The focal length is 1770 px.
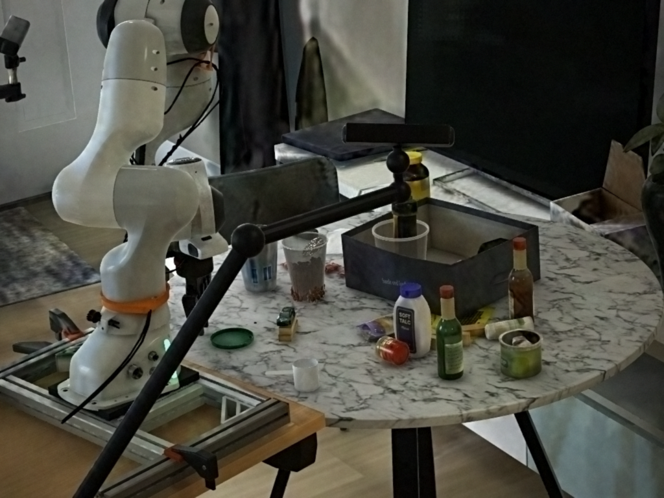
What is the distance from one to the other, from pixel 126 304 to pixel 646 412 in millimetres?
1330

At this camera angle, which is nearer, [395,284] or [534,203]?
[395,284]

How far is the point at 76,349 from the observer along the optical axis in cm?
328.6

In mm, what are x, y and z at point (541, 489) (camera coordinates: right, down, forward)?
(516, 591, 4358)

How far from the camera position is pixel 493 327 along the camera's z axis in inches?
133.91

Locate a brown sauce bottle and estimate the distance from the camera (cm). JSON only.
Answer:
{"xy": [524, 301], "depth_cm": 342.6}

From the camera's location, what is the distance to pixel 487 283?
3546 mm

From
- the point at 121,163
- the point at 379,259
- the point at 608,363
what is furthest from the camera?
the point at 379,259

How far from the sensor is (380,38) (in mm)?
5290

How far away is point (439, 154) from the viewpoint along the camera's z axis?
16.012ft

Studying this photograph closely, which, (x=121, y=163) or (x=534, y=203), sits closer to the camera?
(x=121, y=163)

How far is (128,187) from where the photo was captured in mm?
2963

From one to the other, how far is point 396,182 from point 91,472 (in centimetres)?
64.9

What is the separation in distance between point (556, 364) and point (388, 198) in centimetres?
69.1

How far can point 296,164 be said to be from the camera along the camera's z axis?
14.304ft

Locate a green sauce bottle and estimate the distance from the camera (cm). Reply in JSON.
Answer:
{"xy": [444, 347], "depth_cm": 323.2}

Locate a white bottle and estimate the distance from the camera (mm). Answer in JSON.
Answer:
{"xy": [407, 310], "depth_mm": 3330}

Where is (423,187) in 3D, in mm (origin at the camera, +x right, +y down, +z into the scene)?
(205, -138, 3961)

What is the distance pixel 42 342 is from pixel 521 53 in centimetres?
155.6

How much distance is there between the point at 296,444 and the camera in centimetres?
304.4
